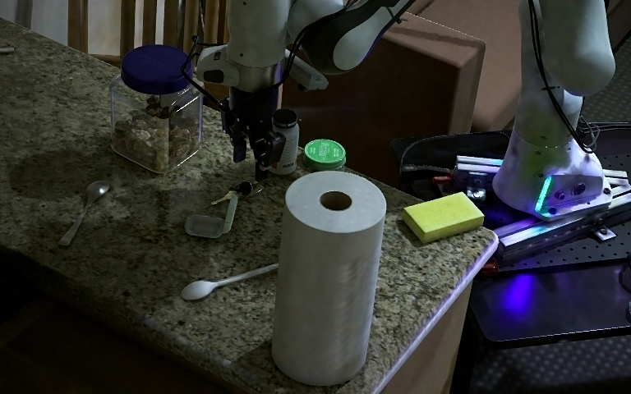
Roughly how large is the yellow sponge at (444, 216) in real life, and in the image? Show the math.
Actual size ≈ 11.9 cm
Edge pixels: (409, 227), (477, 206)
Apparent size = √((477 - 409)² + (227 - 206)²) = 71 px
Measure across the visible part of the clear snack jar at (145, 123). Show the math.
Actual size ≈ 15.1 cm
Edge pixels: (111, 123), (202, 124)
Apparent size = √((202 - 111)² + (124 - 123)²) = 91 px
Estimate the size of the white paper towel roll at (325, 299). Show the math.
Actual size ≈ 30.7 cm
Edge pixels: (318, 385), (338, 171)
Apparent size = √((338 - 318)² + (385 - 171)²) = 215 px
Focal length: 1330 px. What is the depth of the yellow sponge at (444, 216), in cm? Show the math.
Distance from the camera = focal length × actual size / apparent size = 1330 × 11.9 / 71 = 222.9 cm
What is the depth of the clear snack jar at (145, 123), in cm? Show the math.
Distance from the camera = focal length × actual size / apparent size = 1330 × 15.1 / 91 = 220.7 cm
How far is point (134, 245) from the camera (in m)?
2.053
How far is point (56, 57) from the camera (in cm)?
244.1
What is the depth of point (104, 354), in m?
1.999
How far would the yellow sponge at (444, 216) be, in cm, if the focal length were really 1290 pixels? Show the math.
Distance from the camera = focal length × actual size / apparent size = 1290 × 11.9 / 71 = 216.2 cm
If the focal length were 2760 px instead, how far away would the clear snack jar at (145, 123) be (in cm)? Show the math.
Distance from the camera = focal length × actual size / apparent size = 2760 × 15.1 / 91 = 458.0 cm
